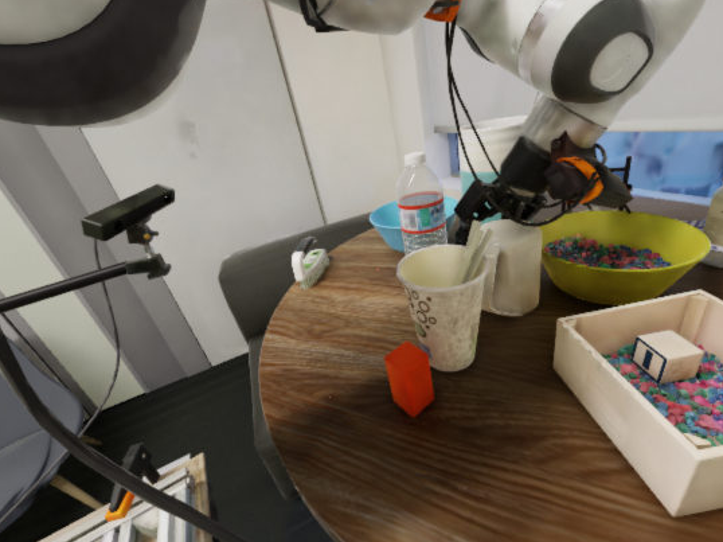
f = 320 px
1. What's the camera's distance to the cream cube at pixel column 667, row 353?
25.7 cm
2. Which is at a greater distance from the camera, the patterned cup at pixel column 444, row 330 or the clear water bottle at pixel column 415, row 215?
The clear water bottle
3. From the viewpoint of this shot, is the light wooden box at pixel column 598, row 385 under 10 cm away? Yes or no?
No
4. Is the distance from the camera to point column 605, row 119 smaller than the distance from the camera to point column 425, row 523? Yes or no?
No
